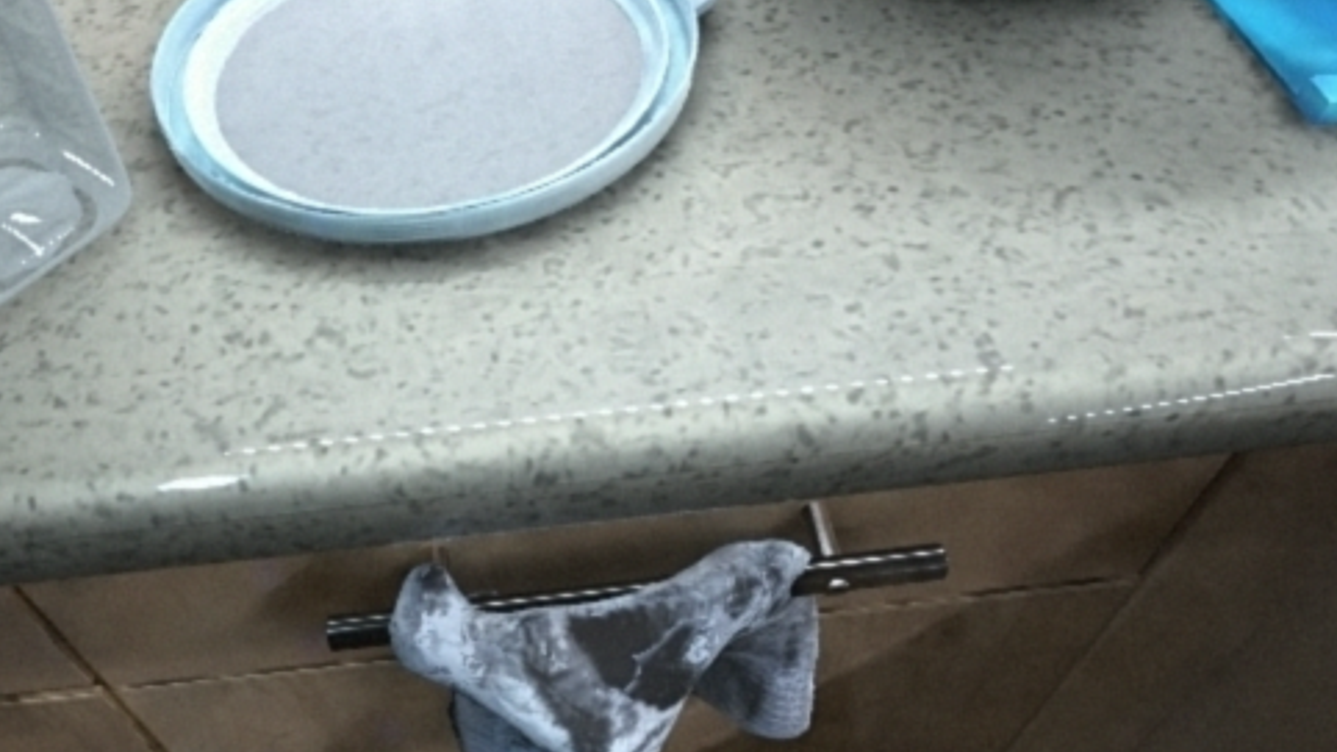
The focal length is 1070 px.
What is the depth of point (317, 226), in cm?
32.2
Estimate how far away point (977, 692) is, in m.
0.51
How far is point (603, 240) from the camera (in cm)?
32.6
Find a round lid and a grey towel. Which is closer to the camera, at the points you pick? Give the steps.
Round lid: pixel (533, 62), depth ≈ 37.5 cm
Grey towel: pixel (558, 703), depth ≈ 30.3 cm
Depths: 30.3 < 37.5
Closer: grey towel
